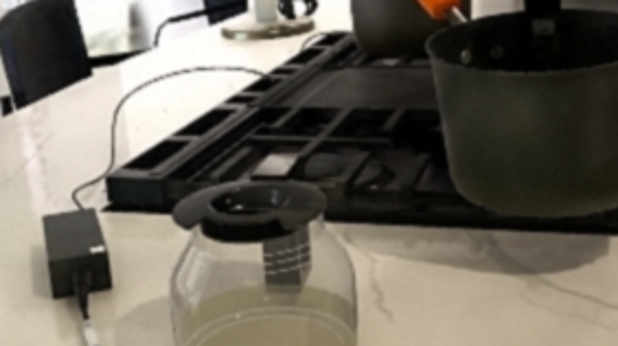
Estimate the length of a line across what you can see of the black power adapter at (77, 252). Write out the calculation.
True size ≈ 4.6 cm
Edge pixels: (46, 258), (107, 248)
Apparent size = √((107 − 46)² + (258 − 248)²) = 62 px
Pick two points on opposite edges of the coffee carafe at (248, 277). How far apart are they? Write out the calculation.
True size ≈ 11.4 cm
Edge pixels: (169, 286), (352, 266)
Apparent size = √((352 − 169)² + (286 − 266)²) = 184 px
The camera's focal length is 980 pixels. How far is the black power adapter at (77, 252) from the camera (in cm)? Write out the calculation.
Depth = focal length × true size ÷ apparent size = 980 × 4.6 ÷ 62 = 72.7 cm
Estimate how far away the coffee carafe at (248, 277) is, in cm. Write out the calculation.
Depth = focal length × true size ÷ apparent size = 980 × 11.4 ÷ 184 = 60.7 cm
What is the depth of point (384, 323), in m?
0.661
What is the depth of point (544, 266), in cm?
72.8
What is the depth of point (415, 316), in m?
0.667
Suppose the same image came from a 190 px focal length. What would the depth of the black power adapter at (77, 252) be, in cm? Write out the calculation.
Depth = focal length × true size ÷ apparent size = 190 × 4.6 ÷ 62 = 14.1 cm
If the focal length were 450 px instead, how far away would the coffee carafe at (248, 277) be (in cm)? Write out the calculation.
Depth = focal length × true size ÷ apparent size = 450 × 11.4 ÷ 184 = 27.9 cm
